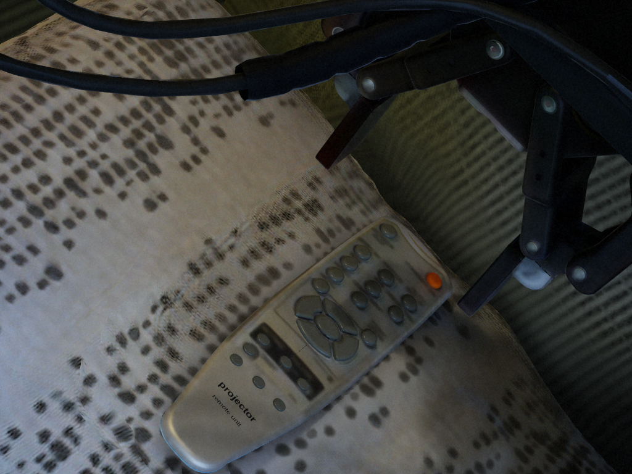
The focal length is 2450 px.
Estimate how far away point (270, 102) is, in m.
1.016
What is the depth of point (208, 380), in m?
0.892
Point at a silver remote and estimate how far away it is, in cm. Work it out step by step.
Position in the image: (225, 415)
Edge pixels: (262, 304), (339, 396)
Span in pixels = √((339 - 262)² + (396 - 304)²) = 120 px
Physical span ≈ 4.5 cm
Depth = focal length × physical span / span in pixels = 2450 × 4.5 / 120 = 91.9 cm
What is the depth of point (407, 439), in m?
0.931
